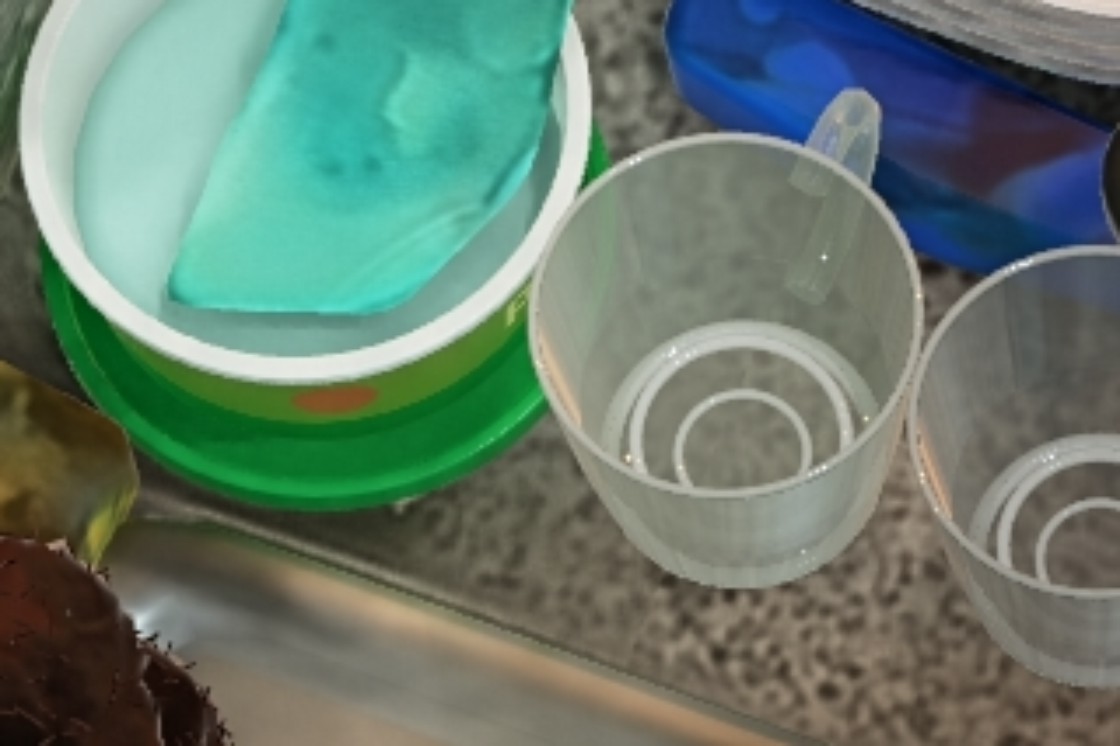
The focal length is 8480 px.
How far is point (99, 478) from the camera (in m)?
1.768
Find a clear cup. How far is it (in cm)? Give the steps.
Location: (736, 358)
Opposite edges: (681, 137), (792, 580)
Size in pixels = sqrt((792 - 681)^2 + (580 - 137)^2) = 457 px
Real size: about 9.9 cm
Distance from the camera = focal length * real size / size in pixels = 8480 * 9.9 / 457 = 183.7 cm
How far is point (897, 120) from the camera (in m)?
1.777
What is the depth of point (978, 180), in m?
1.770
